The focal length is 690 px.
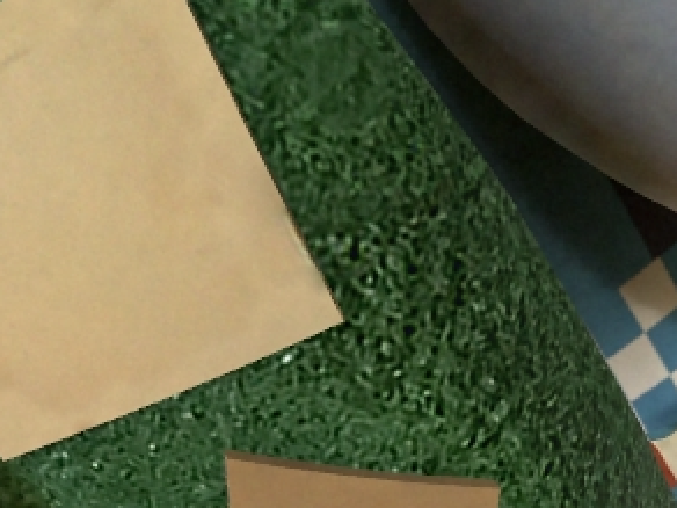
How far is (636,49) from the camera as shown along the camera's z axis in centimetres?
14.6

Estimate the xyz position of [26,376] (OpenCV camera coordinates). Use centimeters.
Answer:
(-5.5, 2.4, 11.6)

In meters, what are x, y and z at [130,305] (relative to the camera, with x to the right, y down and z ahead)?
(-0.034, 0.009, 0.112)

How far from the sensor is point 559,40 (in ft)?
0.532

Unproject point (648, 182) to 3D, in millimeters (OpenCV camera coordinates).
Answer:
(96, -20, 201)

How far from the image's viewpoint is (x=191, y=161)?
0.106 metres

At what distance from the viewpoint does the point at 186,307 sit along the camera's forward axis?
113 millimetres

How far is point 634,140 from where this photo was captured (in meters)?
0.177

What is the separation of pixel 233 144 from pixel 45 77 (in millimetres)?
33

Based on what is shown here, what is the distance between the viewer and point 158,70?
10.2 cm

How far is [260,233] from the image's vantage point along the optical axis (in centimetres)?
11.0

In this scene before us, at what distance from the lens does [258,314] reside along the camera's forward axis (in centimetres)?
11.3

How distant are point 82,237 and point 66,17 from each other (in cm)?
3.6

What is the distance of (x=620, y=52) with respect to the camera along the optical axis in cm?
14.9
